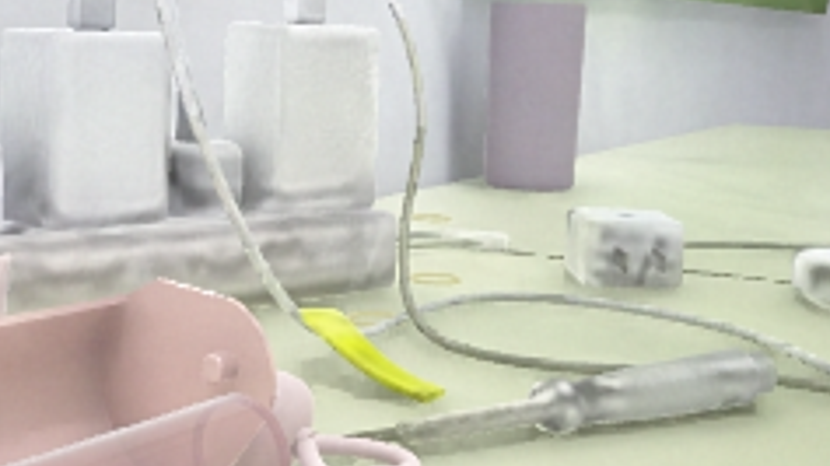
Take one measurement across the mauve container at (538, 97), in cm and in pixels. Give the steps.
Real size ~ 5.2 cm
Edges: (487, 95), (581, 99)
Size in the image = sqrt((581 - 487)**2 + (99 - 95)**2) = 94 px
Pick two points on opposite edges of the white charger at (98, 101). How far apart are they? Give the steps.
Real size ~ 5.1 cm
Edges: (0, 101), (171, 101)
Size in the image = 171 - 0 = 171 px
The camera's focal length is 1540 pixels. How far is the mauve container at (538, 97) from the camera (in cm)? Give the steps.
Distance = focal length * real size / size in the image = 1540 * 5.2 / 94 = 85.2 cm
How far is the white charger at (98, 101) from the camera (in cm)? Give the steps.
Distance = focal length * real size / size in the image = 1540 * 5.1 / 171 = 45.9 cm
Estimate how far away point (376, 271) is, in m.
0.522
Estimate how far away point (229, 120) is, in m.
0.513
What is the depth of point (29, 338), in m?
0.286
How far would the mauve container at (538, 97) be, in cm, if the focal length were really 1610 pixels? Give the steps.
Distance = focal length * real size / size in the image = 1610 * 5.2 / 94 = 89.1 cm
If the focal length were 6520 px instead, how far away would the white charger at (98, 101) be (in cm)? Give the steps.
Distance = focal length * real size / size in the image = 6520 * 5.1 / 171 = 194.5 cm
